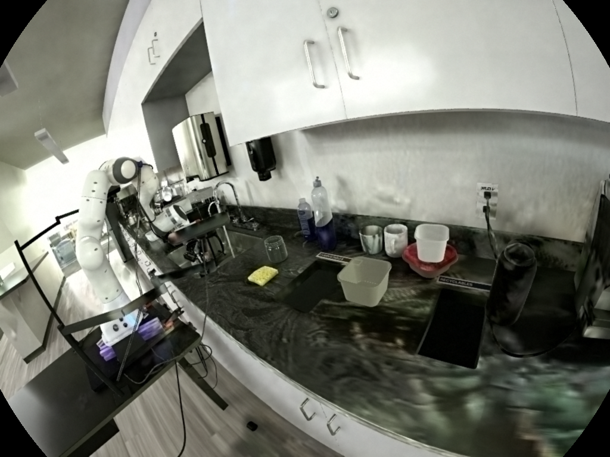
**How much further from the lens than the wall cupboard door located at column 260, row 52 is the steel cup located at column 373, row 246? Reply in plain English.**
I'd say 331 millimetres.

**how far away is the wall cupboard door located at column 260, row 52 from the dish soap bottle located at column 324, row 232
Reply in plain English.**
About 626 millimetres apart.

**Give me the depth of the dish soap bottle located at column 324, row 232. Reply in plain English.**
The dish soap bottle located at column 324, row 232 sits about 860 millimetres away.

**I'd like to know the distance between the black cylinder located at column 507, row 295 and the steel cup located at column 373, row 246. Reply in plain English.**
I get 484 millimetres.

